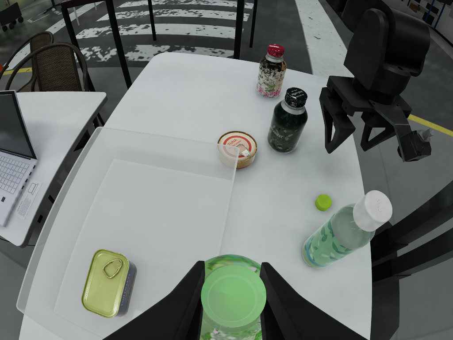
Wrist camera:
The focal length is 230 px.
Is the white capped bottle @ [326, 244] at a distance of less than 10 cm from the tips of the gripper fingers? Answer yes or no.
No
left/right distance from the fingertips to the dark bottle @ [283, 118]
9.4 cm to the right
which way in the cam pic up or down so the jaws face the yellow topped tin can @ [115, 293]
Down
In gripper-forward terms, how far away is the yellow topped tin can @ [115, 293] from the tips?
11.1 cm
How much more forward travel do the fingers need to be level with the dark bottle @ [283, 118]?
32.7 cm
